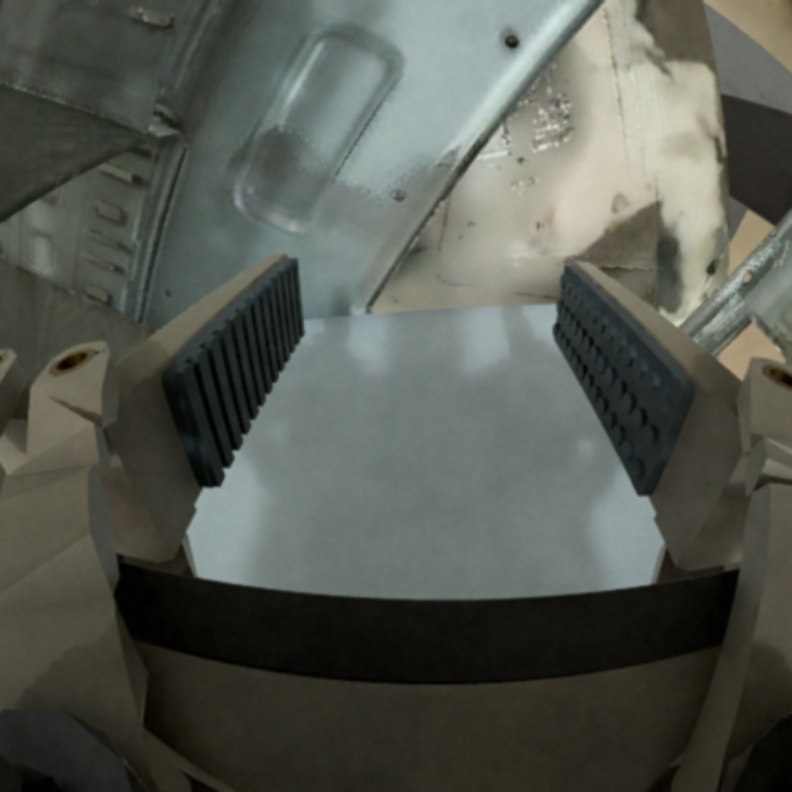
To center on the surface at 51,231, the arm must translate left.
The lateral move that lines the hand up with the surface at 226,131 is 0.072 meters to the left.
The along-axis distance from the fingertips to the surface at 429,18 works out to 0.050 meters.
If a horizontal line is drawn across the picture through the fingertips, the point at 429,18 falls above it.
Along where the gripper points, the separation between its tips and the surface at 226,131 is 0.054 meters.
